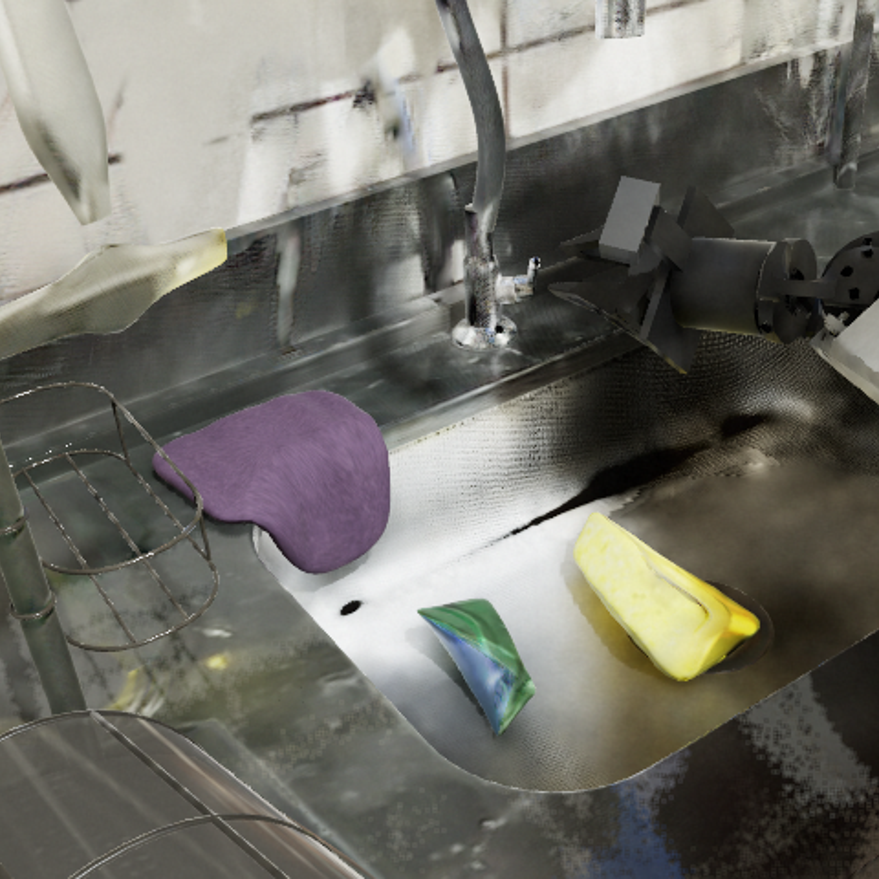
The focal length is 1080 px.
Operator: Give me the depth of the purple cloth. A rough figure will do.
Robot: 69 centimeters
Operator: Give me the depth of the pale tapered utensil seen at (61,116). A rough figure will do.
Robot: 35 centimeters
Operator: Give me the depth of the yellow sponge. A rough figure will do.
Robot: 66 centimeters
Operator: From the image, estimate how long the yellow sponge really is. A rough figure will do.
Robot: 12 centimeters
